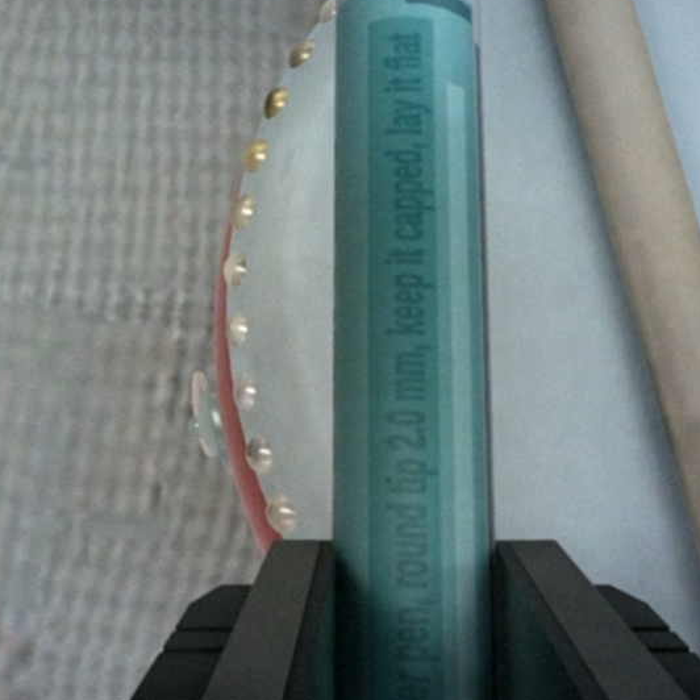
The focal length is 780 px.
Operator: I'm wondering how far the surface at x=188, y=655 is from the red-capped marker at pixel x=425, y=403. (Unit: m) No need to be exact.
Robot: 0.03 m
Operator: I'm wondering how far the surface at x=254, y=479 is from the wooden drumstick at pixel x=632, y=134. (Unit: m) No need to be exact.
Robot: 0.10 m
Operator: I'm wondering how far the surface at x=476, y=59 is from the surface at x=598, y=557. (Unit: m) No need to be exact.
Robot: 0.10 m
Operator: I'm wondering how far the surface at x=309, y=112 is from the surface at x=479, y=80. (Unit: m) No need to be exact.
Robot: 0.08 m
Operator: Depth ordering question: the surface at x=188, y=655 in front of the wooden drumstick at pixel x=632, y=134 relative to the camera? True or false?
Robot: true
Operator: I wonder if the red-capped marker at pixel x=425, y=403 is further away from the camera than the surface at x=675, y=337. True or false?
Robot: false
